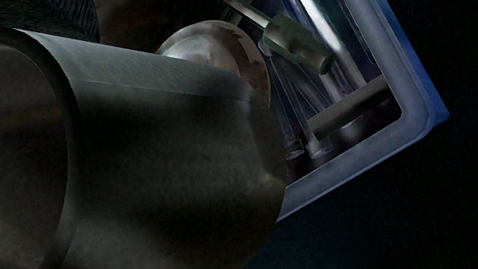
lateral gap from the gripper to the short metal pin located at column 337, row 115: 6.5 cm to the right
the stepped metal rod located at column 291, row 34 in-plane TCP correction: 4.5 cm to the right, then 5.3 cm up
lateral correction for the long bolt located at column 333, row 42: right
